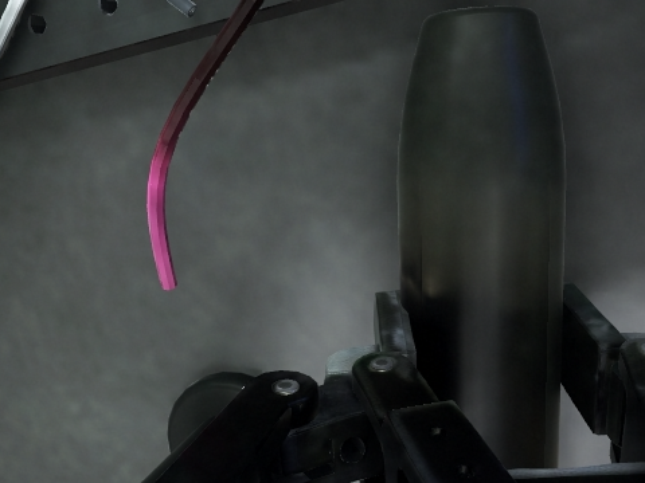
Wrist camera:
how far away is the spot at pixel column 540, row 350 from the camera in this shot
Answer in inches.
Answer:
5.4 in
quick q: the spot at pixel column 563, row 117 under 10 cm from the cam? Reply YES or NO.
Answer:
NO
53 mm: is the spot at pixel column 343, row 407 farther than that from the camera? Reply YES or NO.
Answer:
YES
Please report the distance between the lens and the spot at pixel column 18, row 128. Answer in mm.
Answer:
223 mm
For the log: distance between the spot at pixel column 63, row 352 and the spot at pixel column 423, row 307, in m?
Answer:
0.158 m
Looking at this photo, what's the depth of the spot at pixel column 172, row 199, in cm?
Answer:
21.1 cm
